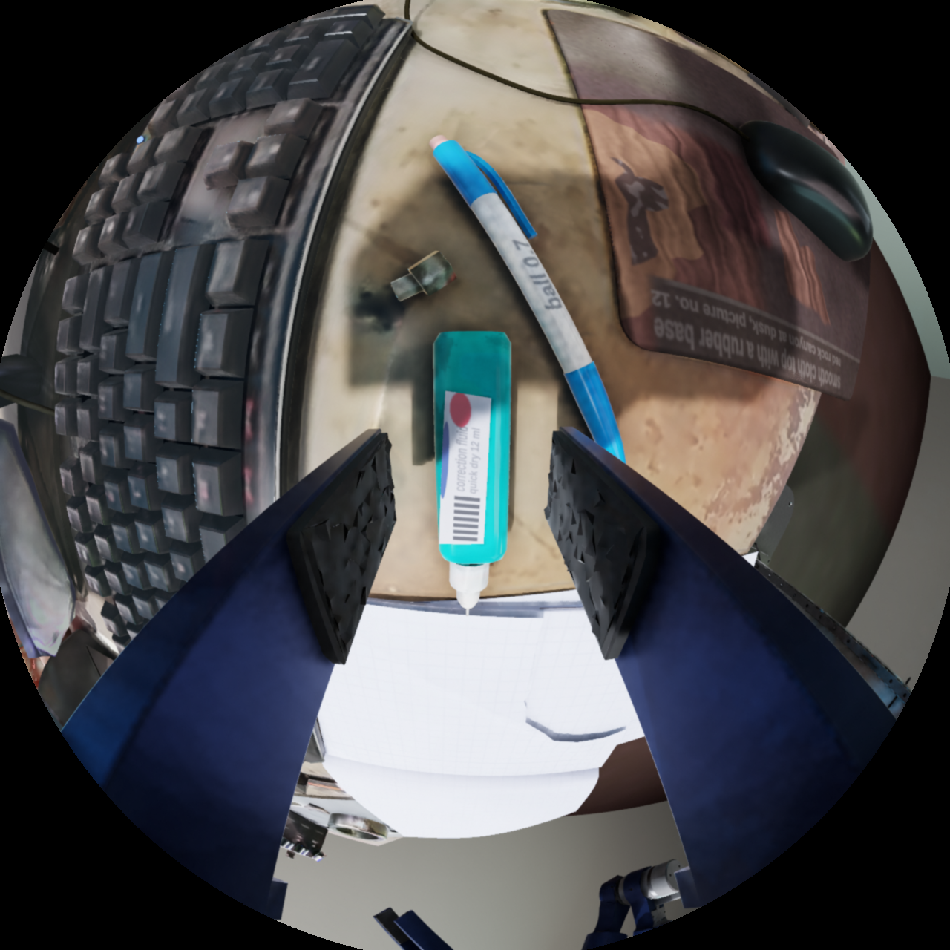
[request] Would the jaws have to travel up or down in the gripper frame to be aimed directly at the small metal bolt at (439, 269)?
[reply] You'd move up.
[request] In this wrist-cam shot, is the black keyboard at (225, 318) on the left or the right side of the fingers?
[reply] Left for the black keyboard at (225, 318).
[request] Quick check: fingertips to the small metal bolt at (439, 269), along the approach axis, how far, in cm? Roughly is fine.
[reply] Roughly 2 cm.
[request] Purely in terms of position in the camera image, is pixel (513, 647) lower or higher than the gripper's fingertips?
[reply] In the camera image, pixel (513, 647) appears lower than the gripper's fingertips.
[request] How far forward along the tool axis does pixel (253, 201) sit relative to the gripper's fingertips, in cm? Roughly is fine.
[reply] Close to 1 cm.
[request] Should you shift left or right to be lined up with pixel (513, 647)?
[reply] Right, I think.
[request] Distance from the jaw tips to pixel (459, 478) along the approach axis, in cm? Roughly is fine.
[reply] 1 cm forward.
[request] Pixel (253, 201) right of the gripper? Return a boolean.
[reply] false
